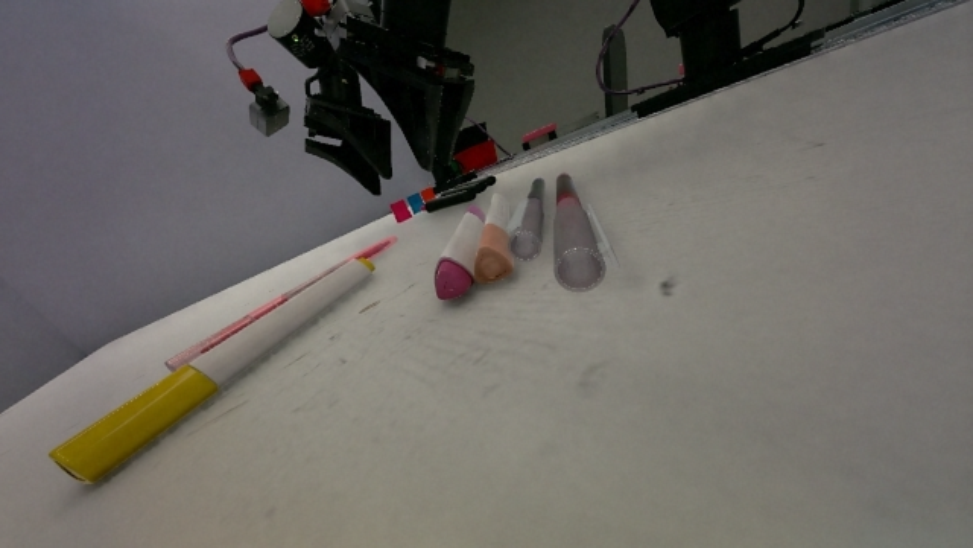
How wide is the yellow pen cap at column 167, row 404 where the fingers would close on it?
0.5 inches
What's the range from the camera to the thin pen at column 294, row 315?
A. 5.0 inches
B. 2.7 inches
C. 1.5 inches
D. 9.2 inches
A
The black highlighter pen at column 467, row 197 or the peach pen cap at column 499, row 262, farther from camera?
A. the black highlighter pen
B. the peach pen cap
A
